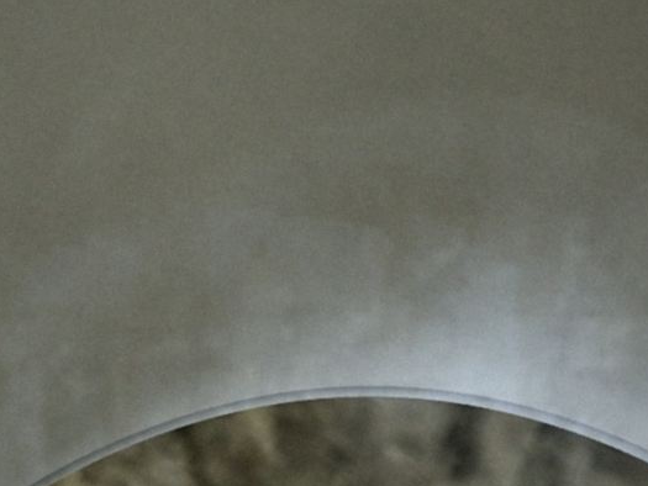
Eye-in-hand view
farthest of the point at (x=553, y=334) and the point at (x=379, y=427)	The point at (x=379, y=427)
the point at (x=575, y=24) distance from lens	9 centimetres
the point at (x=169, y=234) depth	10 centimetres
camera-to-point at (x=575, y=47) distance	9 centimetres
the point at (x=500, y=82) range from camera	9 centimetres
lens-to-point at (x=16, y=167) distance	9 centimetres
